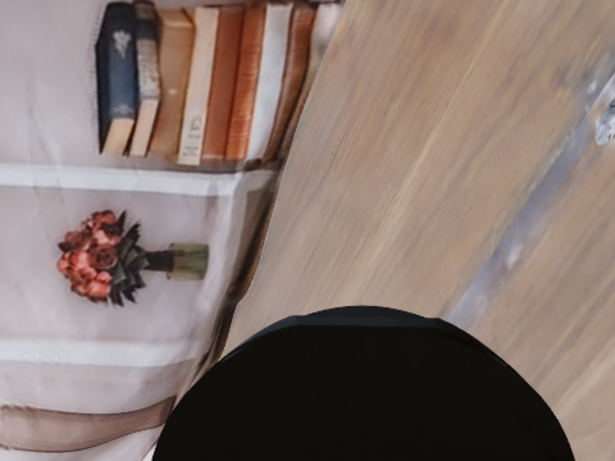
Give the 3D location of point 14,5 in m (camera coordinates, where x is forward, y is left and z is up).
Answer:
(0.571, 0.179, 0.137)

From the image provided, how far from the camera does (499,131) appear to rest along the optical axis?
0.42m

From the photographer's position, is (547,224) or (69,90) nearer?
(547,224)

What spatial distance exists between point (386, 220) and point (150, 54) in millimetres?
200

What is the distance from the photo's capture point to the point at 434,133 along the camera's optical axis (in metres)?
0.48

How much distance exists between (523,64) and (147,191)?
1.173 ft

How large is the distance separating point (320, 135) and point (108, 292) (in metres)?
0.23

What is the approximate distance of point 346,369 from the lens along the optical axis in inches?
6.11

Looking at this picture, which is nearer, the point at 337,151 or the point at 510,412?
the point at 510,412

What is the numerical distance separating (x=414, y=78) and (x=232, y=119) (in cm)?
18.8

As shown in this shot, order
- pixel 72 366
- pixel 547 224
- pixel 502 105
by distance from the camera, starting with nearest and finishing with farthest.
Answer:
pixel 547 224, pixel 502 105, pixel 72 366

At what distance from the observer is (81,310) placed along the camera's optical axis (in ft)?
2.49

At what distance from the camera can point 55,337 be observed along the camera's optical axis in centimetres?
77.6

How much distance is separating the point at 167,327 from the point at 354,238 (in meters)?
0.27

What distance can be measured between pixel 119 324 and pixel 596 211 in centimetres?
50.6

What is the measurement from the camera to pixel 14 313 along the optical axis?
2.468 ft

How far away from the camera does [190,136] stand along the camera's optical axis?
661 millimetres

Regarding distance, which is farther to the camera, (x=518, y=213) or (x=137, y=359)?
(x=137, y=359)

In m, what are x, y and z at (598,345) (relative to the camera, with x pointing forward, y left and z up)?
(0.346, -0.110, -0.043)

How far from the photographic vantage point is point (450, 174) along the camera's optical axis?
1.521ft

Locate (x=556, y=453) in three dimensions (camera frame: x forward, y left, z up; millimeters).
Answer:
(149, -40, -36)

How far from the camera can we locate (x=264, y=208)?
2.389 ft

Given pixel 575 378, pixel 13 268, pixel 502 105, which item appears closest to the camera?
pixel 575 378
